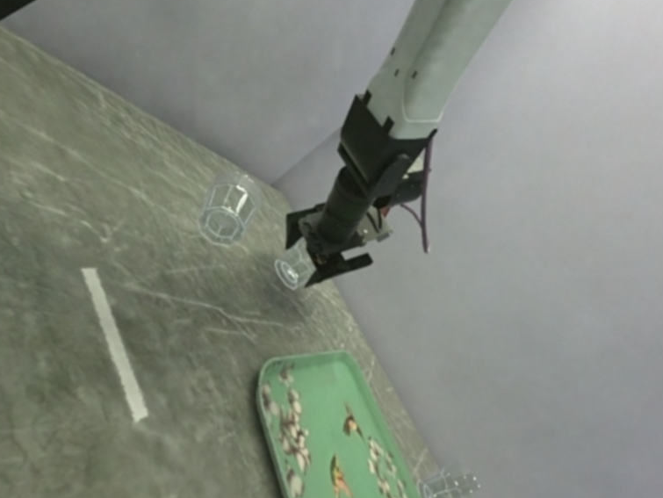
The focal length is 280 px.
Operator: depth from camera for the clear glass located at (233, 205)
Answer in millimetres.
Robot: 362 millimetres
Operator: 200 millimetres — is the green tray located at (336, 428) closer than that to the camera? (Y/N)
Robot: N
Operator: Distance from camera to pixel (233, 116) minus distance to pixel (208, 475): what is it? Answer in millimetres.
Robot: 404 millimetres
